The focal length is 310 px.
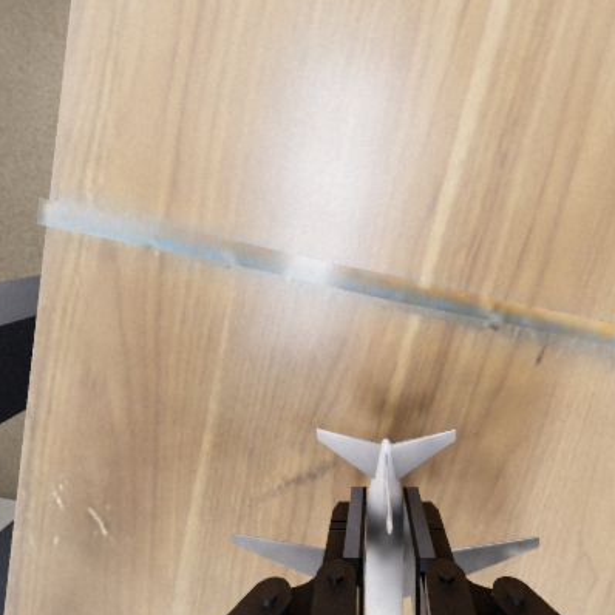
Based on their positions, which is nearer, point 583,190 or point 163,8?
point 583,190

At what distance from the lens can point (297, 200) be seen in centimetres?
17.4

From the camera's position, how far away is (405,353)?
0.187 meters

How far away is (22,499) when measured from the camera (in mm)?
267

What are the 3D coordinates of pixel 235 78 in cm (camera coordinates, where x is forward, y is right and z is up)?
(16.1, -3.4, 12.7)

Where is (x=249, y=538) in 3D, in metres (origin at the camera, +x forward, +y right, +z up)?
(0.159, -0.017, -0.093)

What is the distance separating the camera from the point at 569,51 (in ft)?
0.387

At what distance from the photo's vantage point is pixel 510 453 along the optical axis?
0.192m

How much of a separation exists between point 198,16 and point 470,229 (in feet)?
0.612

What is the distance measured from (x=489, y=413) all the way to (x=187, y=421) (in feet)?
0.618

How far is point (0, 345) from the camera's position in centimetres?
49.7

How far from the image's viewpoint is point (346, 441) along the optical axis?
0.128 metres

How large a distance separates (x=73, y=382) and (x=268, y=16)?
0.240 m

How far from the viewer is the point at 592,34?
113 millimetres

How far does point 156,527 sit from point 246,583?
71 millimetres

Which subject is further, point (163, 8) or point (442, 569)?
point (163, 8)

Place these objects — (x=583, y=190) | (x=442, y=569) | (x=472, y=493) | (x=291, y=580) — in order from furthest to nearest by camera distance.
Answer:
(x=291, y=580) → (x=472, y=493) → (x=583, y=190) → (x=442, y=569)

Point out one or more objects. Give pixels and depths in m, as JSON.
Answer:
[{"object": "toy aeroplane", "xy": [377, 584], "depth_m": 0.144}]
